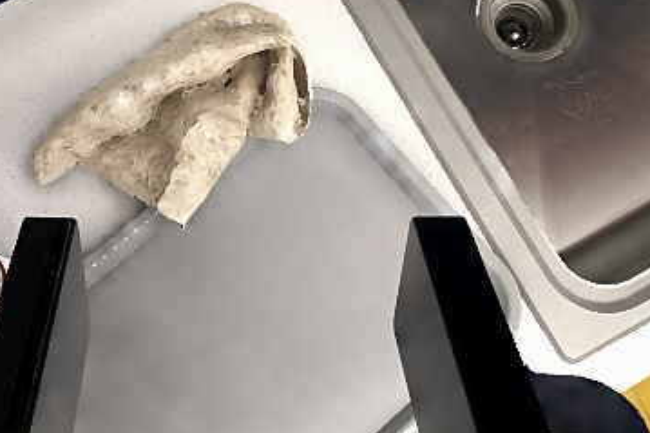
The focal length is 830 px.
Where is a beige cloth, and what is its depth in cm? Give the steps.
Location: (154, 142)
Edges: (110, 181), (294, 36)
Size in pixels = √((294 − 110)² + (181 − 36)²) = 234 px
Actual size ≈ 21.2 cm
Distance = focal length × actual size / size in pixels = 830 × 21.2 / 234 = 75.2 cm
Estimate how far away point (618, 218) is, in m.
0.902
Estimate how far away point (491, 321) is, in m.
0.095
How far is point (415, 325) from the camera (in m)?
0.109
